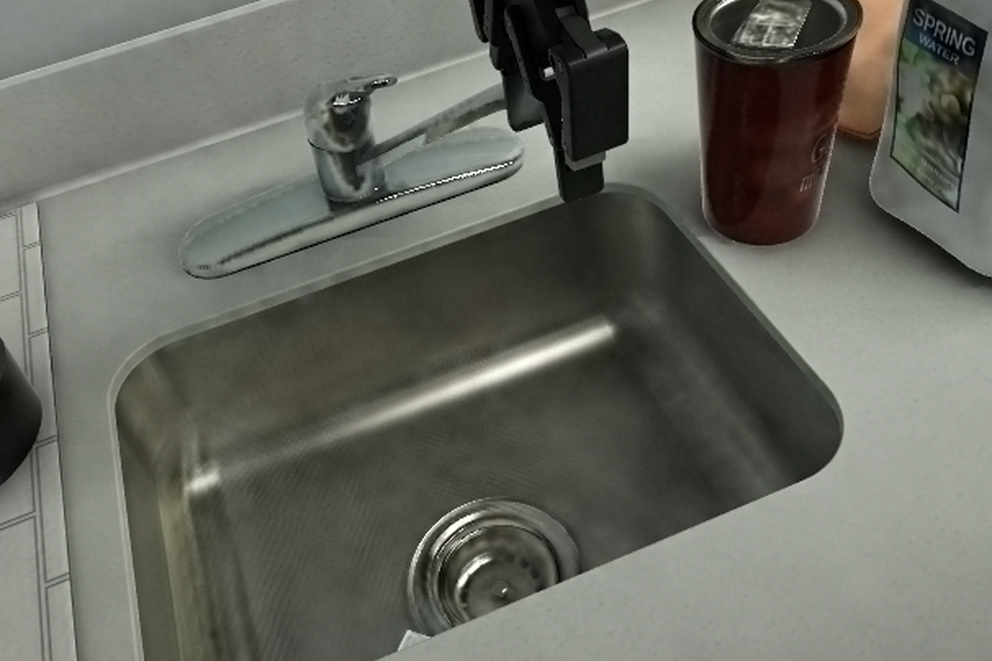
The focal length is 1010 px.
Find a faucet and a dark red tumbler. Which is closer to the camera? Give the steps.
Faucet: pixel (359, 175), depth ≈ 68.6 cm
Dark red tumbler: pixel (778, 193), depth ≈ 59.8 cm
Compare the depths: 59.8 < 68.6
Closer: dark red tumbler
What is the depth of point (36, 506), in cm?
56.2
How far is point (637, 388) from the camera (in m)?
0.753
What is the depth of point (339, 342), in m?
0.722
